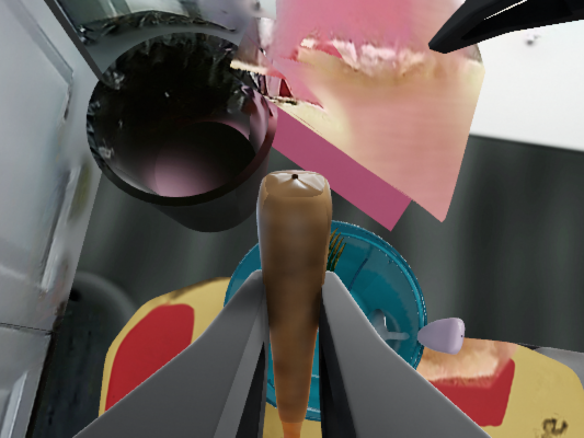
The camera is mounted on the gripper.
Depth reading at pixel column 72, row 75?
The camera's distance to pixel column 72, row 75 comes out to 826 millimetres.
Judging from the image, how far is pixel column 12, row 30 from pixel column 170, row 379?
The vector from pixel column 12, row 30 to pixel column 170, row 379 has a length of 719 millimetres.
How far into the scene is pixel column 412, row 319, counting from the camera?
Seen from the camera, pixel column 412, row 319 lies at a depth of 364 millimetres.
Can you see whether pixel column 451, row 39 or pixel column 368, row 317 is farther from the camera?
Of pixel column 451, row 39 and pixel column 368, row 317, the more distant from the viewpoint is pixel column 368, row 317.
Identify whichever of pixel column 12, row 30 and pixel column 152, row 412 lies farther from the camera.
Depth comparison of pixel column 12, row 30 and pixel column 152, row 412: the farther is pixel column 12, row 30.
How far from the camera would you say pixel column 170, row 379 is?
The range from the camera to pixel column 170, row 379 is 69 millimetres.
